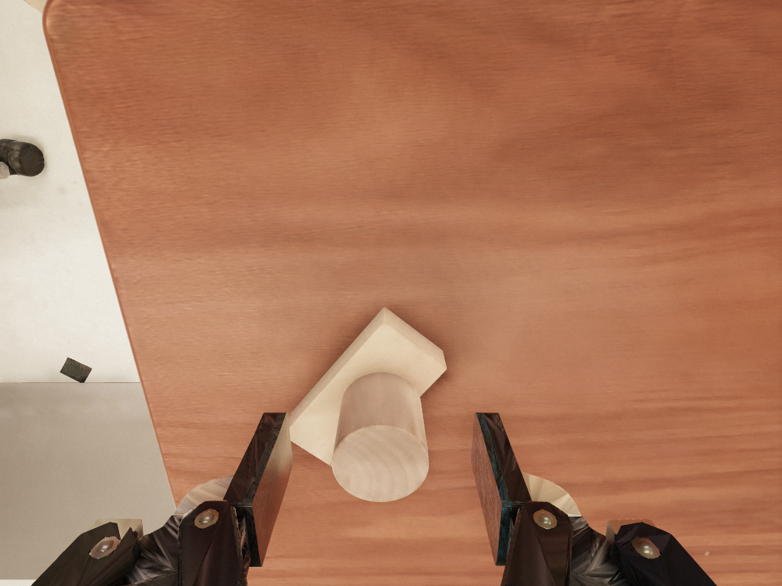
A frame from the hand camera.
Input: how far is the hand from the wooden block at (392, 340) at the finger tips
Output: approx. 2.9 centimeters
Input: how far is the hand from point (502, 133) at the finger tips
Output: approx. 10.4 centimeters
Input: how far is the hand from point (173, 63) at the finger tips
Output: approx. 13.1 centimeters
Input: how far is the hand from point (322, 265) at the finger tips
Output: approx. 5.9 centimeters
